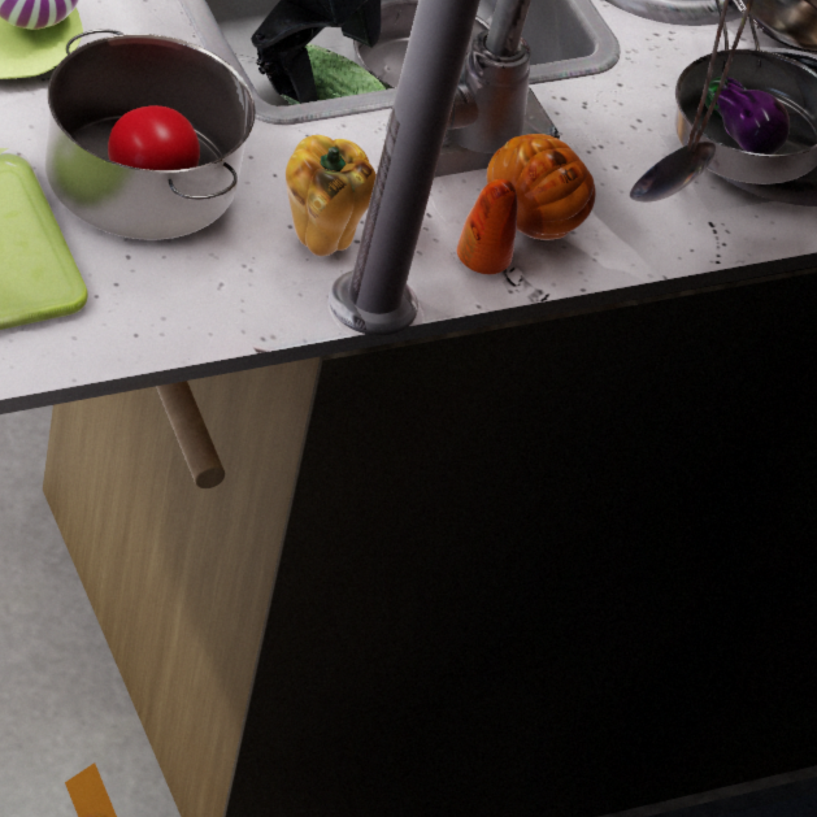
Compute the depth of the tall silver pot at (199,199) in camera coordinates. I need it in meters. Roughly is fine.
about 1.7m
